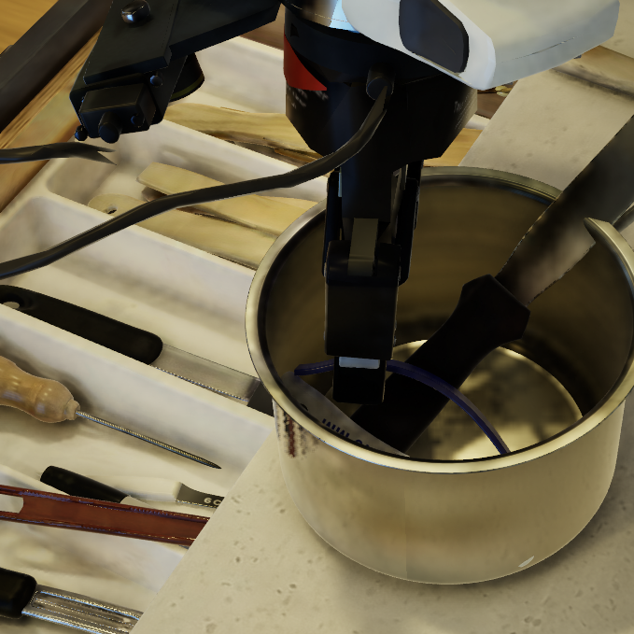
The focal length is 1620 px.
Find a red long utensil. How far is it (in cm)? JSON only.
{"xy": [155, 527], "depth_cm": 87.1}
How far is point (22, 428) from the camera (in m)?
0.98
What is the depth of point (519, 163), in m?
0.89
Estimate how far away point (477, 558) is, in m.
0.69
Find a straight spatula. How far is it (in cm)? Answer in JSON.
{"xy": [538, 253], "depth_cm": 71.8}
